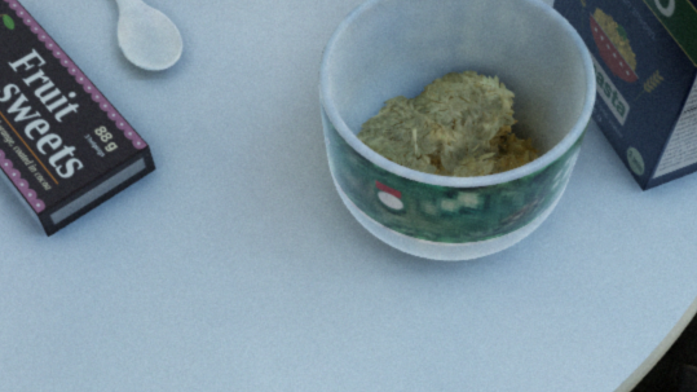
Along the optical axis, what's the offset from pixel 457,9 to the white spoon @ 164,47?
8.4 cm
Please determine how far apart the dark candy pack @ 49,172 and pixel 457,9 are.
21.4 cm
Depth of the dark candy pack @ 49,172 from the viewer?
47.1 cm
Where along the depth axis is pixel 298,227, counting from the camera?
47.3 cm
